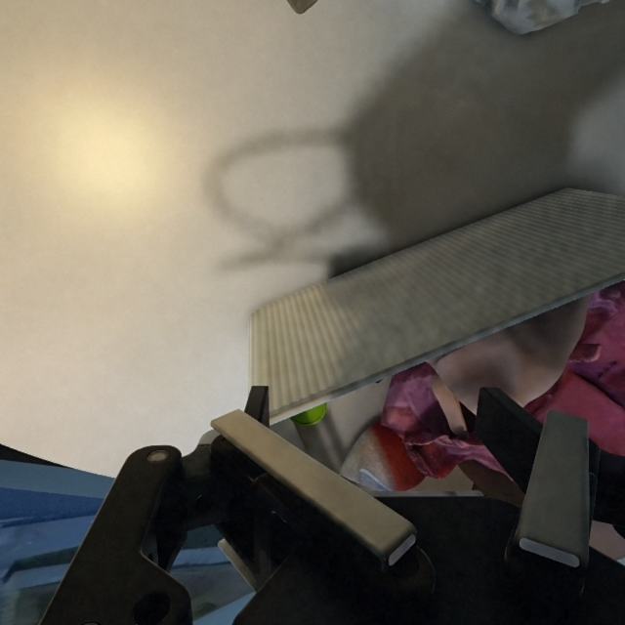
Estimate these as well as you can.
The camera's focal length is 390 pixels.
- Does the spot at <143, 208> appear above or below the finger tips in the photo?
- above
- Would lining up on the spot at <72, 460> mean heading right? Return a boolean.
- false
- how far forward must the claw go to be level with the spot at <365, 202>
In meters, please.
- 0.212 meters
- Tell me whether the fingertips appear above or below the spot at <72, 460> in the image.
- above
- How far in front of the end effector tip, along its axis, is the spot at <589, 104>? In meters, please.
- 0.229 meters
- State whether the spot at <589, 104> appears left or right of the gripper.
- right
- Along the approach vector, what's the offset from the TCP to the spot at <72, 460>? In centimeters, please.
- 20.8 centimeters
